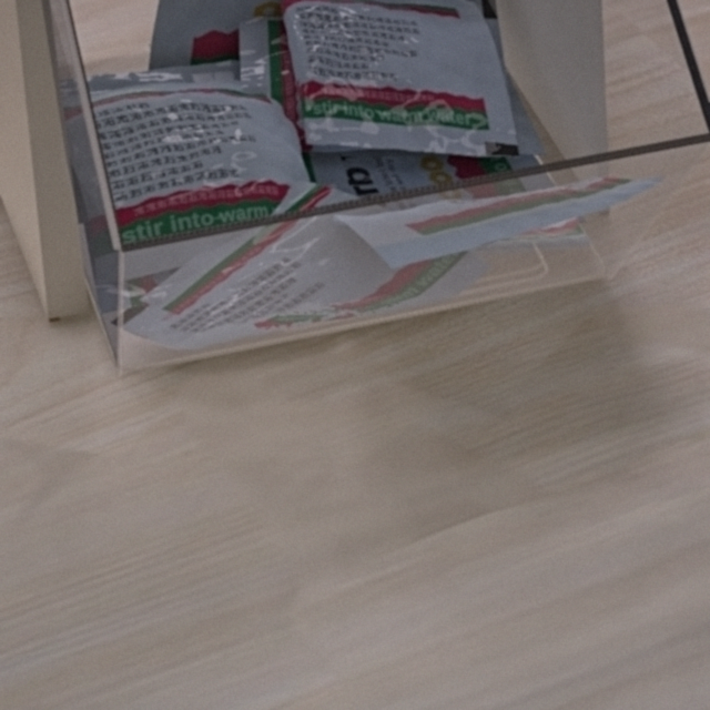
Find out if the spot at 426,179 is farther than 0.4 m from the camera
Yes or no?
yes

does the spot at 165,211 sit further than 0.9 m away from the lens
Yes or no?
no

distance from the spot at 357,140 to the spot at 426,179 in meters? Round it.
0.02

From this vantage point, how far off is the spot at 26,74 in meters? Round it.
0.60

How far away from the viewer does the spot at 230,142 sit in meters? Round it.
0.63

